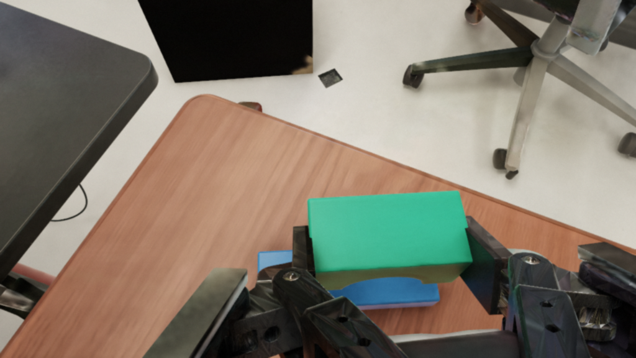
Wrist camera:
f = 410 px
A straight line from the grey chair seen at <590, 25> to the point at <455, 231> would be 777 mm long.
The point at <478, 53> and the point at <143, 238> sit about 1103 mm from each other.
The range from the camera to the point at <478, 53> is 1115 mm.
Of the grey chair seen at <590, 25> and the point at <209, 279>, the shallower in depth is the point at <209, 279>.
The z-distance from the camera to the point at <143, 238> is 228 mm.
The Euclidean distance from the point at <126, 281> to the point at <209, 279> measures 130 mm.
